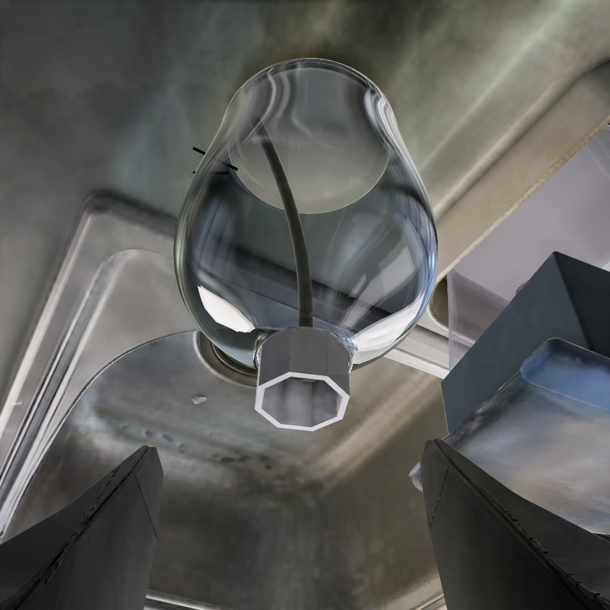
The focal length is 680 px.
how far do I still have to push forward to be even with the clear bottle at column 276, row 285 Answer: approx. 3.1 centimetres
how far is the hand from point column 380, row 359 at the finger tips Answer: approx. 44.7 centimetres
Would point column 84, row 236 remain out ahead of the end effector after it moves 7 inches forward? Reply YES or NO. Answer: NO
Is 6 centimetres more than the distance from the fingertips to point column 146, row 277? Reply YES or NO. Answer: NO
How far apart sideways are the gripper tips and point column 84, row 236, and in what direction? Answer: left by 7.6 centimetres
